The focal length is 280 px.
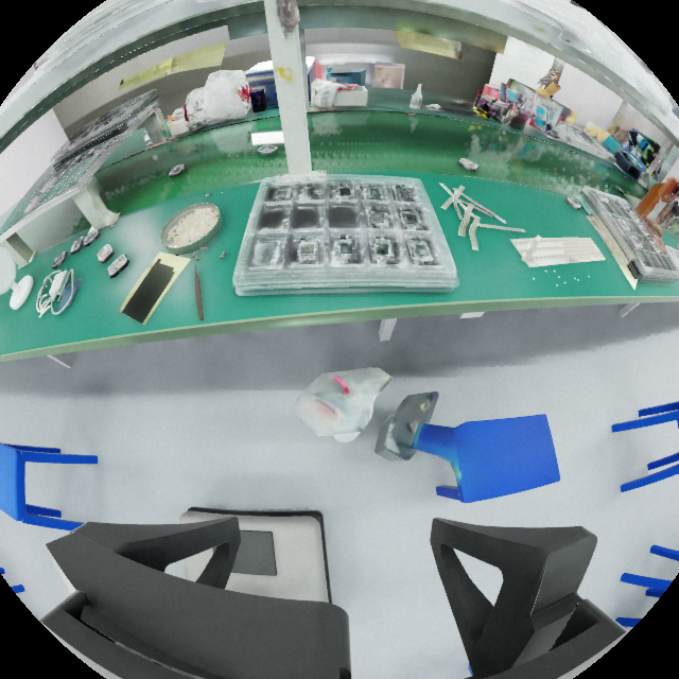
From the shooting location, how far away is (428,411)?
773 mm

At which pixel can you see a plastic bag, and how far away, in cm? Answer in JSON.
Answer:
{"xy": [337, 406], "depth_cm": 57.3}

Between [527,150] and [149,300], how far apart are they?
1.10 metres

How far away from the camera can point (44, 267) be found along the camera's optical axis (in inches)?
17.12

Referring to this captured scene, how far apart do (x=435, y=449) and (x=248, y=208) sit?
0.71m

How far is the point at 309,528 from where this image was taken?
693 millimetres

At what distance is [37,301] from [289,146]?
0.66 metres

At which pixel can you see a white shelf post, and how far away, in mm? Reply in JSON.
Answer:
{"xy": [295, 104], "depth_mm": 336}

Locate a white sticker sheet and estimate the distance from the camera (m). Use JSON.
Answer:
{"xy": [532, 250], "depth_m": 0.416}

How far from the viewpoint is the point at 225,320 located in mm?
356

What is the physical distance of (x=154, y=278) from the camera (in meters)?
0.39

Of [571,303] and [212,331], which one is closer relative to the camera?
[212,331]

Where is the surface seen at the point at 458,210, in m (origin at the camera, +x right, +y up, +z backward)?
(0.217, 0.235, -0.450)

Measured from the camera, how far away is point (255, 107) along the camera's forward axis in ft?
2.21

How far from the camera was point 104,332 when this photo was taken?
35.0 cm

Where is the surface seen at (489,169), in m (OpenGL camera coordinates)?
(0.370, 0.420, -0.544)

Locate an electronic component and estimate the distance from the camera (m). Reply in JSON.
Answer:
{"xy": [420, 256], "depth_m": 0.357}

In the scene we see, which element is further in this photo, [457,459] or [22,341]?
[457,459]

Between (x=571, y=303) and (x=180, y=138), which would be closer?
(x=571, y=303)

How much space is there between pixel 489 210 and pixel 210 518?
3.585 ft

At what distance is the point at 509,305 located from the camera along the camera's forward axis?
0.38 m
